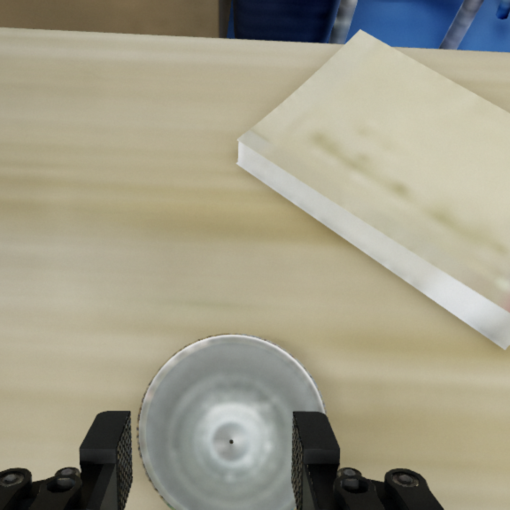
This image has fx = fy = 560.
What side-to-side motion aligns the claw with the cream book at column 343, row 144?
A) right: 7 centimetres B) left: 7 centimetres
A
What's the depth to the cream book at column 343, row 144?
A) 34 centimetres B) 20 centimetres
A
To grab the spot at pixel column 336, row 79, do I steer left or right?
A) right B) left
A
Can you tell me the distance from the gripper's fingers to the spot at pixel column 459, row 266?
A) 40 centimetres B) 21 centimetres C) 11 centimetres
B
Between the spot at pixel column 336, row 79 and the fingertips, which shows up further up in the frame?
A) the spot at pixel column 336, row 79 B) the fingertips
A
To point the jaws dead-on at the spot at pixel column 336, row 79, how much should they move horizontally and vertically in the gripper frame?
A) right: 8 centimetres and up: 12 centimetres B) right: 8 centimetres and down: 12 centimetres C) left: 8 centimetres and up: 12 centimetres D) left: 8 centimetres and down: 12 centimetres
A
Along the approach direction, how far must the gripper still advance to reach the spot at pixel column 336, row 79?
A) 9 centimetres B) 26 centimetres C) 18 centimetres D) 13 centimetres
B
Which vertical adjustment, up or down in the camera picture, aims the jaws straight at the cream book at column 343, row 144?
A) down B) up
B
